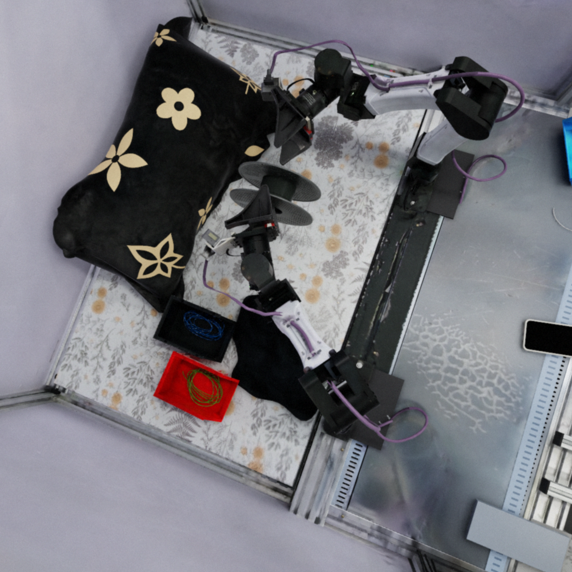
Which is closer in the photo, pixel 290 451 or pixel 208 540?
pixel 208 540

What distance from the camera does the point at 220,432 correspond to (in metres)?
1.202

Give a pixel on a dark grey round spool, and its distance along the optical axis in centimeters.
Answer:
[283, 195], 103.0 centimeters

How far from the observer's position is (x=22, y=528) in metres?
0.699

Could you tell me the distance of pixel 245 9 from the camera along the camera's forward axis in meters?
1.308

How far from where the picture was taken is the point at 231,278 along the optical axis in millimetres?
1249

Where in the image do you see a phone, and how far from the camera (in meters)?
(546, 336), 1.147 meters

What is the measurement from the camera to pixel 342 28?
1.253m

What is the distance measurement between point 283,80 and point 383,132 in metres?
0.322

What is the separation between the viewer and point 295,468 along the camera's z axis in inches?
46.23

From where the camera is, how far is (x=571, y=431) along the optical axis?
44.79 inches

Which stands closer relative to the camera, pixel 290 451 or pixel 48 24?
pixel 48 24

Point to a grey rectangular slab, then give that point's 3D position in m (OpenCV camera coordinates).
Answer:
(519, 542), at (0.531, 0.585, 1.090)

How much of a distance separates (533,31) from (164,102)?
2.808 feet

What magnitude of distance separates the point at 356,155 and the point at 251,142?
288 millimetres

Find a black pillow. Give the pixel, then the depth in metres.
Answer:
[201,107], 1.097 metres

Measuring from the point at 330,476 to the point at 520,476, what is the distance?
1.465 ft

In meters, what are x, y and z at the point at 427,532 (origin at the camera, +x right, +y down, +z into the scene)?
(0.334, 0.585, 1.128)

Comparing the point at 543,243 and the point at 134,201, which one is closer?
the point at 134,201

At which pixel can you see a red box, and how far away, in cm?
(171, 391), 121.6 cm

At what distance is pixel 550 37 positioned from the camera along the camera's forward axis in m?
1.052

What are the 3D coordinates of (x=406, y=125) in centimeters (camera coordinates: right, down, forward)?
(32.7, -43.5, 125.7)
